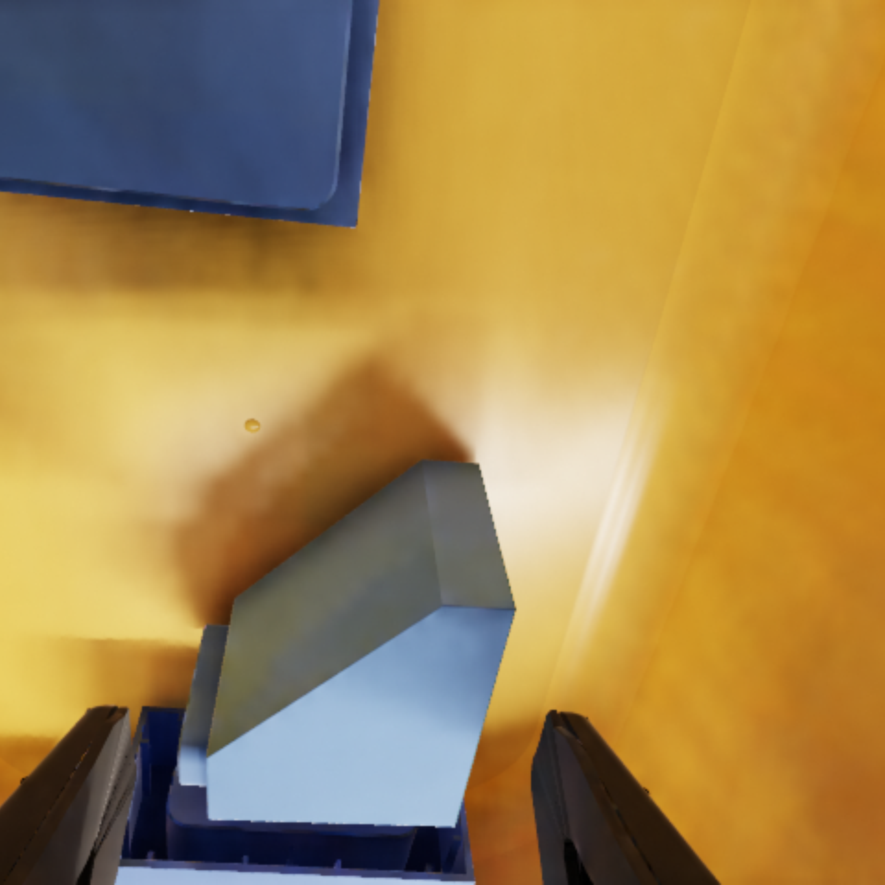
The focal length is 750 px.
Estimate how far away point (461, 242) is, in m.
0.101
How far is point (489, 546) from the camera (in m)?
0.102
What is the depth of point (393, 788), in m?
0.112
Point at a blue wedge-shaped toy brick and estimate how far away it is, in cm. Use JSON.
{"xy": [353, 624], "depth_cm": 10.3}
